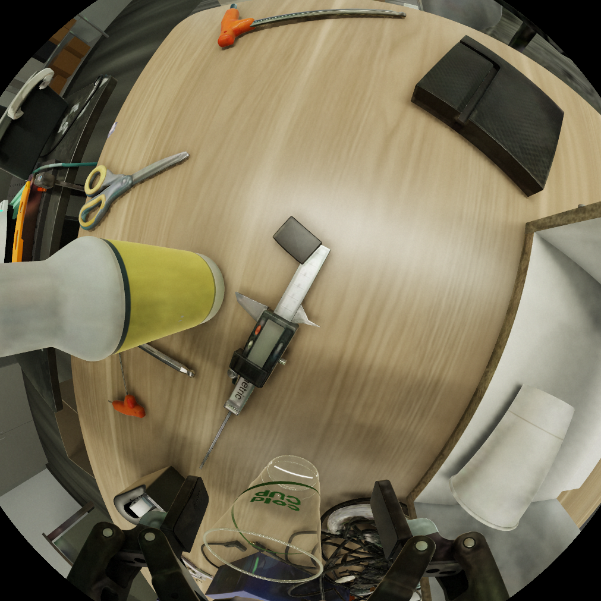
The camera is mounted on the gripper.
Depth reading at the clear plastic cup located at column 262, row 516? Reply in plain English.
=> The clear plastic cup located at column 262, row 516 sits 0.13 meters from the camera.
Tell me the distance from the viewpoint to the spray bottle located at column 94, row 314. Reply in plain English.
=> The estimated depth of the spray bottle located at column 94, row 314 from the camera is 0.09 meters.
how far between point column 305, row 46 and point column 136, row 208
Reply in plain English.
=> The distance of point column 305, row 46 from point column 136, row 208 is about 0.27 meters.
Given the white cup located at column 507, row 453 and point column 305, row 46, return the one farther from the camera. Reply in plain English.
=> Looking at the white cup located at column 507, row 453 and point column 305, row 46, the one further back is point column 305, row 46.
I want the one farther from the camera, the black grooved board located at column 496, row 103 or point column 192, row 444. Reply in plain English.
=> As for the black grooved board located at column 496, row 103 and point column 192, row 444, the farther away is point column 192, row 444.
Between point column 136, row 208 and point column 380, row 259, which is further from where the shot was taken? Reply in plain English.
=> Between point column 380, row 259 and point column 136, row 208, the more distant from the lens is point column 136, row 208.
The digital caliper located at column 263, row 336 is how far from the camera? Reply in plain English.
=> The distance from the camera to the digital caliper located at column 263, row 336 is 0.20 meters.
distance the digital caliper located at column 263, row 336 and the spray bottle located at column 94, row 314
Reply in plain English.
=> Straight-line distance, the digital caliper located at column 263, row 336 to the spray bottle located at column 94, row 314: 0.13 meters.
